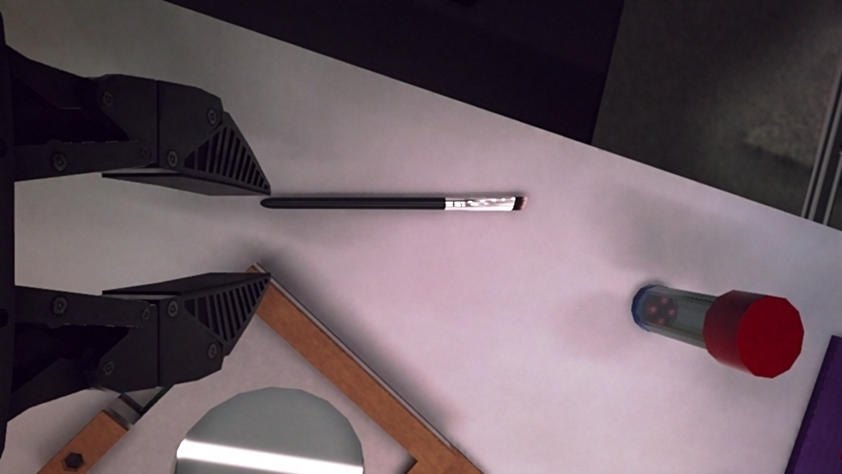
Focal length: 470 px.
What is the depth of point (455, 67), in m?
0.61
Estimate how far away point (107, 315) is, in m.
0.11
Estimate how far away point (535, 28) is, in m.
0.63
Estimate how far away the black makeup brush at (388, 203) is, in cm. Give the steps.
True size ≈ 14.9 cm
Endpoints: (259, 203), (526, 203)
Apparent size = 526 - 259 = 267 px
Distance = focal length × true size / apparent size = 470 × 14.9 / 267 = 26.2 cm
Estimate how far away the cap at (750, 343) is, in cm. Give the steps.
True size ≈ 3.8 cm
Endpoints: (746, 373), (759, 293)
Apparent size = √((759 - 746)² + (373 - 293)²) = 81 px
Distance = focal length × true size / apparent size = 470 × 3.8 / 81 = 22.0 cm
